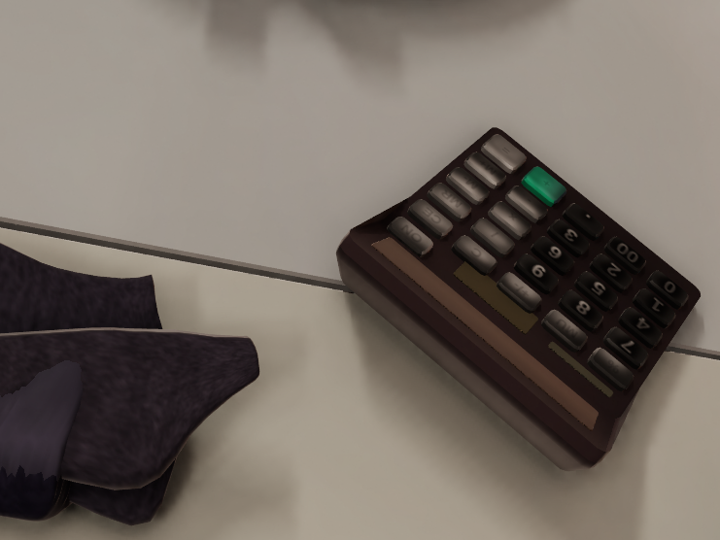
Q1. Checking: how far is the dark blue cloth at (2,373) from my camera right now (centimetres)? Reply in plain English.
A1. The scene depth at the dark blue cloth at (2,373) is 33.5 centimetres.

Q2. distance from camera to the dark calculator at (494,276) (centimetres)? Reply in plain English.
A2. From where the picture was taken, the dark calculator at (494,276) is about 42.9 centimetres away.

Q3. I'd like to know the distance between point (595,331) and the dark calculator at (494,276). In centimetres, please. Reply in plain English.
A3. As the crow flies, point (595,331) to the dark calculator at (494,276) is 4.6 centimetres.

Q4. Checking: how far is point (595,331) from my camera right now (centimetres)? Reply in plain English.
A4. Measured from the camera, point (595,331) is 43.2 centimetres away.

Q5. Estimate how far from the lens point (78,72) is. In centimetres, please. Reply in plain English.
A5. Looking through the camera, point (78,72) is about 45.2 centimetres away.

Q6. If I drew a straight line from point (156,124) to the dark blue cloth at (2,373), how long would it be (centimetres)? Reply in plain English.
A6. A string stretched from point (156,124) to the dark blue cloth at (2,373) would measure 14.8 centimetres.

